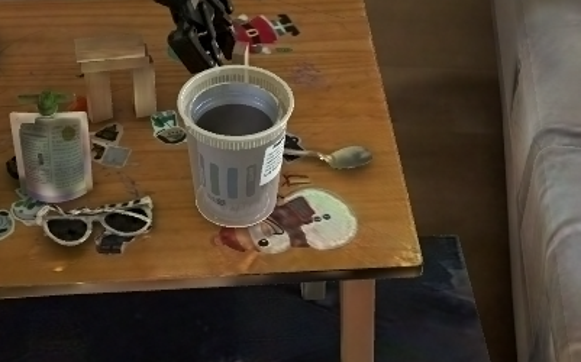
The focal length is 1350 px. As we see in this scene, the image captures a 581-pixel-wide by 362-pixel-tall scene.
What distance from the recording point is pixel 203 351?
1.986m

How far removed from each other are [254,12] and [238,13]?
20 mm

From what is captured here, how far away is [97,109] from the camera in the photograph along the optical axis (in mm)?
1524

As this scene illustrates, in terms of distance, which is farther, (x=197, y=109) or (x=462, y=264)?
(x=462, y=264)

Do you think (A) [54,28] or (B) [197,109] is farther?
(A) [54,28]

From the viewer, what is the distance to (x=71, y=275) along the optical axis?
136.1cm

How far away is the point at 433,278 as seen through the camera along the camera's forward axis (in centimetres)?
210.5

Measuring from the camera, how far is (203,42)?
4.865 feet

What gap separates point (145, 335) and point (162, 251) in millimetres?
641

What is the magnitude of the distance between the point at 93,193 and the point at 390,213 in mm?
320

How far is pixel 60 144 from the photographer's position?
4.582 feet

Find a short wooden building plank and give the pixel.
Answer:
[132,44]

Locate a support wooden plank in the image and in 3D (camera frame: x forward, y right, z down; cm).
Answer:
[100,100], at (151.8, -21.4, -9.1)

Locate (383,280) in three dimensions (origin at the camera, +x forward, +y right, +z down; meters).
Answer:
(2.100, 0.144, 0.154)

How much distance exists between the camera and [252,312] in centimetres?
204.5

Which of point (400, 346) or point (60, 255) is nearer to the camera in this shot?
point (60, 255)

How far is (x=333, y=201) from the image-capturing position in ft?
4.757

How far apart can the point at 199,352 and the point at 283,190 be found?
0.589 m

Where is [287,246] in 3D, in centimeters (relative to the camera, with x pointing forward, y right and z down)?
(139.9, -0.3, 6.8)

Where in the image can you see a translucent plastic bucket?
(216, 173)
